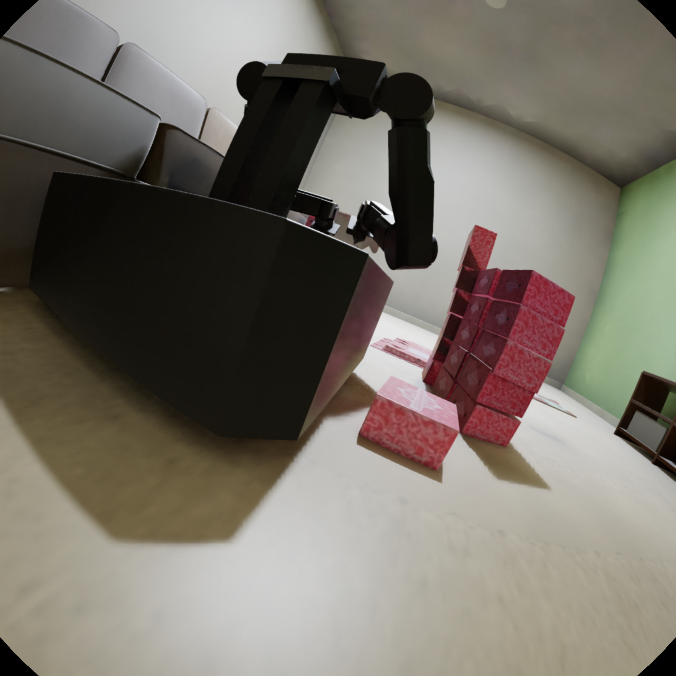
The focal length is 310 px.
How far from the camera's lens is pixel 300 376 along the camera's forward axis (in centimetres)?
29.6

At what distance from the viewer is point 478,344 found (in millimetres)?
710

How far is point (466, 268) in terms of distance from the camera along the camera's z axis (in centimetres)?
89.5

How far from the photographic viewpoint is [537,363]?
1.921ft

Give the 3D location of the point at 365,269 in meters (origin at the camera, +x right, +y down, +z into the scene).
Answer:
(0.027, -0.067, 0.299)

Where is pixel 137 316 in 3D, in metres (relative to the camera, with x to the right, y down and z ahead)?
(-0.213, -0.023, 0.283)

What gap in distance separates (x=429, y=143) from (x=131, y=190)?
1.989 ft

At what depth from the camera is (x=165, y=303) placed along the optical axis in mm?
271

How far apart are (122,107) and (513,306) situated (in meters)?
0.979

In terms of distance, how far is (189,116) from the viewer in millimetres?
1146

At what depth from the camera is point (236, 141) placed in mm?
505

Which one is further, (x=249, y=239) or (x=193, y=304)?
(x=193, y=304)

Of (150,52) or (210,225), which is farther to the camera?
(150,52)

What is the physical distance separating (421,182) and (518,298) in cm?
32.7

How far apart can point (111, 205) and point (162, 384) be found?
225mm

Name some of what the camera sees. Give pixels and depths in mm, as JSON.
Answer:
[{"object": "red box", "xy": [408, 418], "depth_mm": 450}, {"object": "pink box blank", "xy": [405, 349], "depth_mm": 1316}]

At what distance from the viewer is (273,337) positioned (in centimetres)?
26.7
